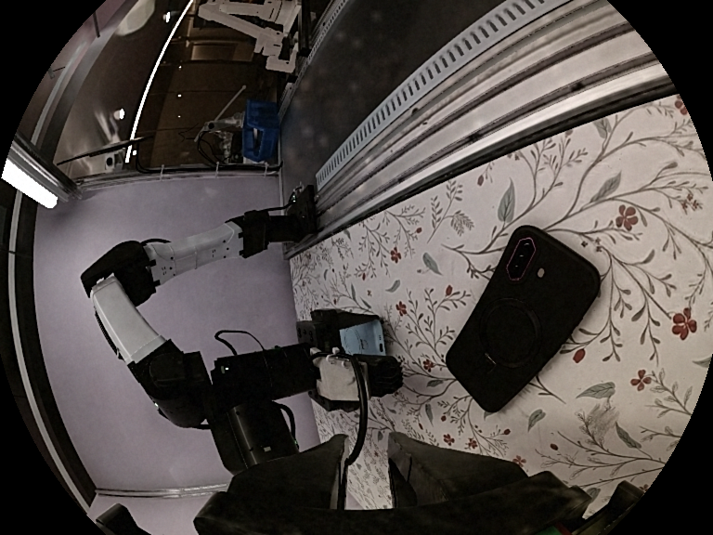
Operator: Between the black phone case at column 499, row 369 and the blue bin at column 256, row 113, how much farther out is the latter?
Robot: about 21.9 in
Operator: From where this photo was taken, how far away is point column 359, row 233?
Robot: about 14.2 in
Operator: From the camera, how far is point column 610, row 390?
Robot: about 3.7 in
